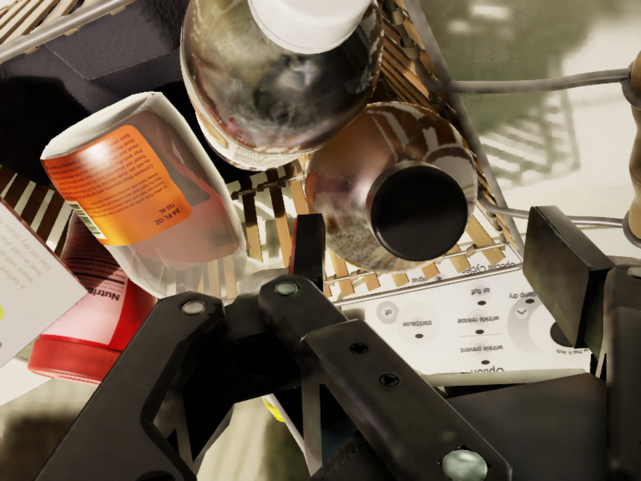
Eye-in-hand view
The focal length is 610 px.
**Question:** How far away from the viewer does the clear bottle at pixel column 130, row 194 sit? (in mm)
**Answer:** 305 mm.

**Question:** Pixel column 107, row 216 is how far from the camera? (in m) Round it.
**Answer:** 0.31 m.

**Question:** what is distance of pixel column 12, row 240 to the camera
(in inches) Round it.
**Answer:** 12 in.

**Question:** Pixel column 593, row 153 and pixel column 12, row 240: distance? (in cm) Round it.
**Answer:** 37 cm.

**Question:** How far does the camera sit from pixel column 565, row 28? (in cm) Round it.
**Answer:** 32 cm.

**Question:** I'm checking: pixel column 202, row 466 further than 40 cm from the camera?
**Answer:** Yes.

